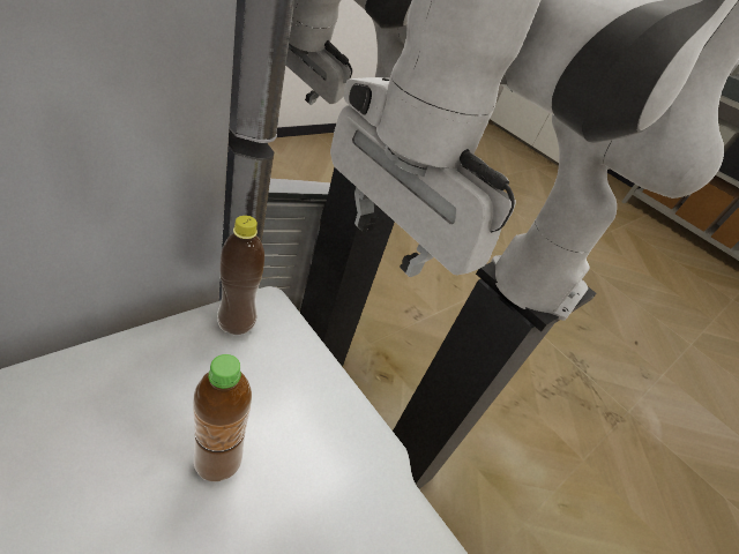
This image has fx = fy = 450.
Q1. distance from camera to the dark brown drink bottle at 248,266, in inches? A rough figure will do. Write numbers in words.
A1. twenty-six inches

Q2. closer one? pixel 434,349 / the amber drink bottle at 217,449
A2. the amber drink bottle at 217,449

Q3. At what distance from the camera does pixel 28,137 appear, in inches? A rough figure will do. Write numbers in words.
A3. nineteen inches

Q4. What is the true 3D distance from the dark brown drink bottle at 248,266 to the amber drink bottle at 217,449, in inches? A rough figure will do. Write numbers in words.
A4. ten inches

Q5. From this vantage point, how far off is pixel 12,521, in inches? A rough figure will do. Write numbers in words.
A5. twenty inches

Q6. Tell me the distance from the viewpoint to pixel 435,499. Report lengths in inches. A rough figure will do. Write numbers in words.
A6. fifty-five inches

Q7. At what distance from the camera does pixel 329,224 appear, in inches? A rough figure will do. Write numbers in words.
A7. forty-nine inches

